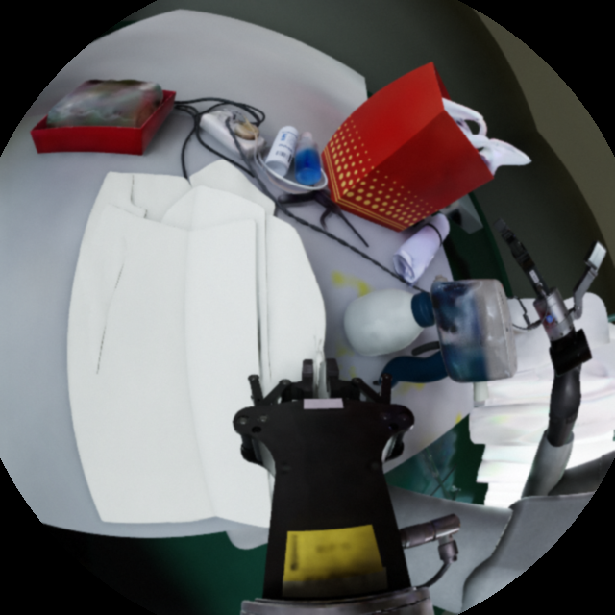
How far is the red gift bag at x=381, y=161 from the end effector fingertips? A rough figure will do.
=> ~0.30 metres
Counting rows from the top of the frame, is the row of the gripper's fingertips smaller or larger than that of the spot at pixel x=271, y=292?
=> larger
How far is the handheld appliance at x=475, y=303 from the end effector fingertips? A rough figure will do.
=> ~0.16 metres
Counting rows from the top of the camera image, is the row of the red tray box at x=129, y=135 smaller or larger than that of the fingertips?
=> smaller
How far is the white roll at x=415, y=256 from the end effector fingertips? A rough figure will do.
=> ~0.35 metres
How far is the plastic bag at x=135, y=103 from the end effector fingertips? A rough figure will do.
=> ~0.42 metres
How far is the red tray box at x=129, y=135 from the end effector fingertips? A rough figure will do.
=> ~0.37 metres
